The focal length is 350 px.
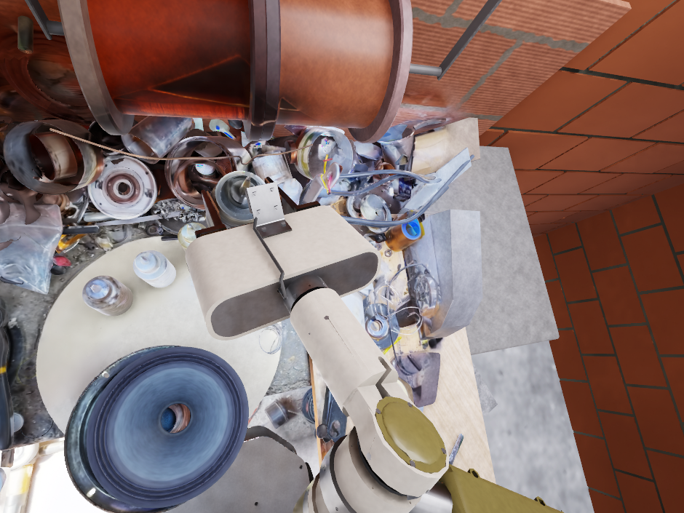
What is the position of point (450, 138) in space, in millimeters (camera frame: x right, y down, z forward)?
(240, -260, 769)

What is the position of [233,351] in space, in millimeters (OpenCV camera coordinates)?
(-187, 165, 622)

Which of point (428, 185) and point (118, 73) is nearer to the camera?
point (118, 73)

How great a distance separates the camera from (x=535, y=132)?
93.1 cm

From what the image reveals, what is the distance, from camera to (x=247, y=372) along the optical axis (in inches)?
24.44

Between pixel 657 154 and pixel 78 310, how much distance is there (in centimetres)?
167.2

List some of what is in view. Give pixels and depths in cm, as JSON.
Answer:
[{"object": "blue-grey speaker cone", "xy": [121, 444], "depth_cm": 47.8}, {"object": "white glue bottle", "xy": [164, 277], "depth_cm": 55.2}, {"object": "stained glue bottle", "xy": [121, 296], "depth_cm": 51.6}, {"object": "black speaker basket", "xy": [79, 419], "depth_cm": 47.2}]

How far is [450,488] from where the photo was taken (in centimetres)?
22.4

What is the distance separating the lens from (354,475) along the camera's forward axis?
0.628 ft

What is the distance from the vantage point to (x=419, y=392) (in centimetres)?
68.0

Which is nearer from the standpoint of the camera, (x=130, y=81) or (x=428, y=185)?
(x=130, y=81)

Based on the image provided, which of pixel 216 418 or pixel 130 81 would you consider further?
pixel 216 418

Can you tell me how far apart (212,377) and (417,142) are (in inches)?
23.22

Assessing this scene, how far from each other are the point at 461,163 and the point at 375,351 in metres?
0.602

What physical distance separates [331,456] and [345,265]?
0.457ft

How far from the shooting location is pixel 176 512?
1.188 metres

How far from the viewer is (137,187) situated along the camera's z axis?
0.597m

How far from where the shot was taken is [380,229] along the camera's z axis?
2.364 ft
